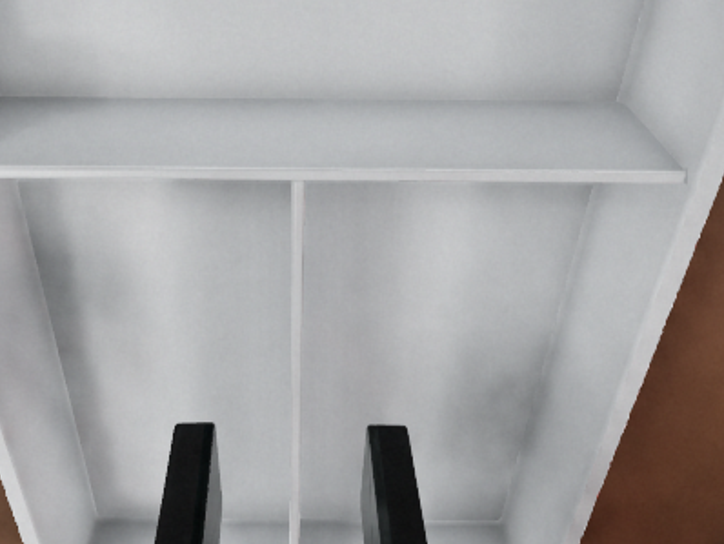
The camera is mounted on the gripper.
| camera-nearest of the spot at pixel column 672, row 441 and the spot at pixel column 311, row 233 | the spot at pixel column 311, row 233 |
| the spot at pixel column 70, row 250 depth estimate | 6.9 in |
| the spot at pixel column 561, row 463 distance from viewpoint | 7.7 in |
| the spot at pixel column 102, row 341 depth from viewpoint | 7.5 in |
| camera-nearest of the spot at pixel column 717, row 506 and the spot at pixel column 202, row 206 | the spot at pixel column 202, row 206 |
